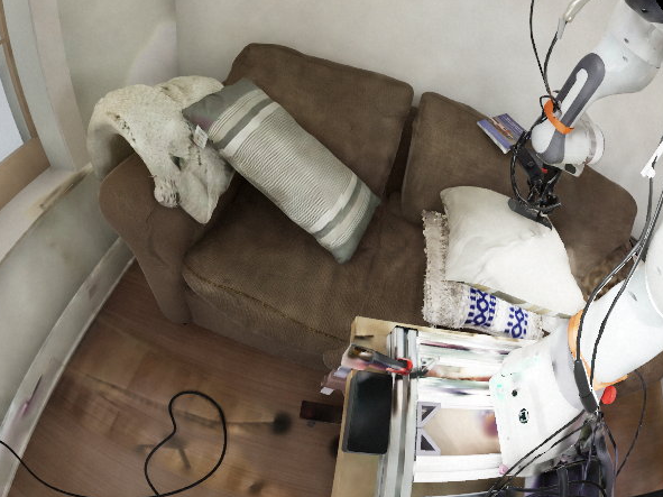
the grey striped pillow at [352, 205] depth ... 907 millimeters
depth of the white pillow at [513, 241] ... 644 millimeters
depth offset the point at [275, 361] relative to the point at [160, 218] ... 471 millimeters
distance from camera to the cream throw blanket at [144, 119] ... 537 millimeters
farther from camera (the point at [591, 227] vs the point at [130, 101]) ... The point at [591, 227]
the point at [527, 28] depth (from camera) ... 766 millimeters
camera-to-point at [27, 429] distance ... 592 millimeters
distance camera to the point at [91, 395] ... 815 millimeters
